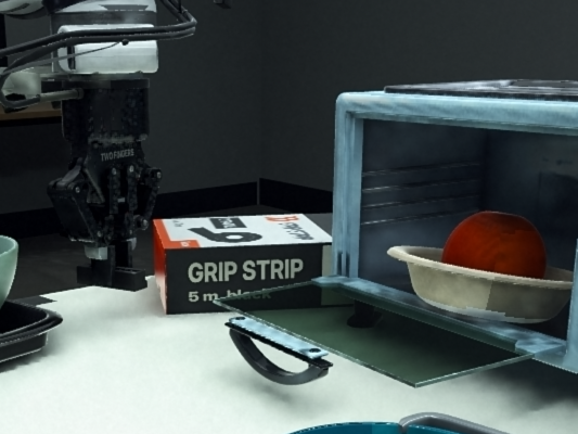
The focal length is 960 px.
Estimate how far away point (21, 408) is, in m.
0.693
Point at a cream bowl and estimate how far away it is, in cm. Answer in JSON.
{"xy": [517, 303], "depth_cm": 69.0}
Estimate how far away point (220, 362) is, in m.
0.779
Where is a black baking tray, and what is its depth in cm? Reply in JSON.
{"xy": [14, 332], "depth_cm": 77.2}
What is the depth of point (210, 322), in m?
0.892
